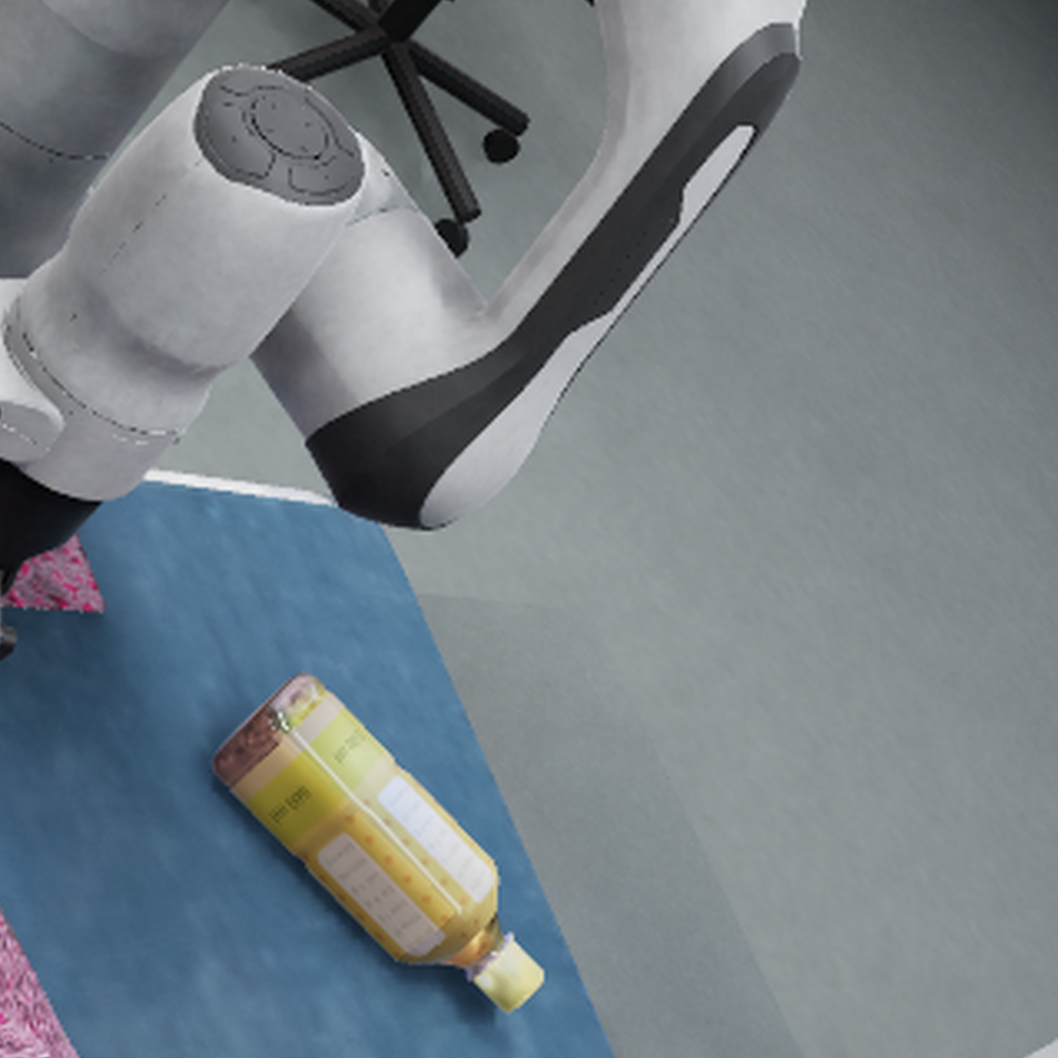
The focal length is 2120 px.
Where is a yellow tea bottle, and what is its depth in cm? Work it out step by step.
Location: (426, 923)
Edges: (253, 713), (493, 962)
Size in the image = sqrt((493 - 253)**2 + (962 - 713)**2) = 346 px
True size ~ 18.1 cm
Depth = focal length * true size / size in the image = 2120 * 18.1 / 346 = 110.9 cm
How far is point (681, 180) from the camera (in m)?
0.802
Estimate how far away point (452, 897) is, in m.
1.076
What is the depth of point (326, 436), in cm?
87.0
